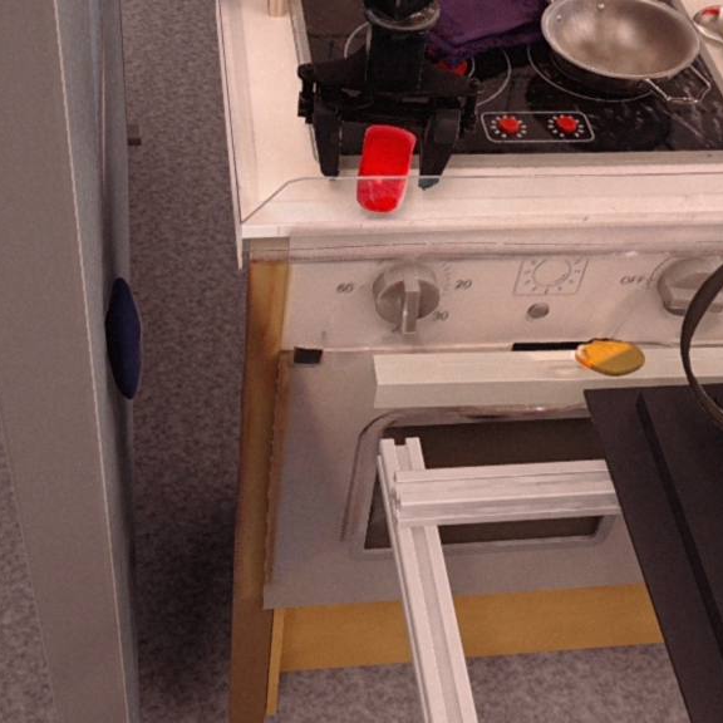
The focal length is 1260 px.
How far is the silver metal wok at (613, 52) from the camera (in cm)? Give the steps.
Physical span ~ 9.2 cm
Edges: (553, 52), (697, 52)
Span in the image = 697 - 553 = 144 px
Distance from the camera = focal length * physical span / span in the image = 1260 * 9.2 / 144 = 80.5 cm
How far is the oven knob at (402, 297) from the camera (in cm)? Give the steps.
Physical span ~ 4.1 cm
Edges: (384, 318), (428, 268)
Span in the image = sqrt((428 - 384)**2 + (318 - 268)**2) = 67 px
Distance from the camera = focal length * physical span / span in the image = 1260 * 4.1 / 67 = 77.1 cm
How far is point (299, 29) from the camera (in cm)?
82.9
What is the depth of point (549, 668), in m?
1.256
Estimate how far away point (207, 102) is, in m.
1.816
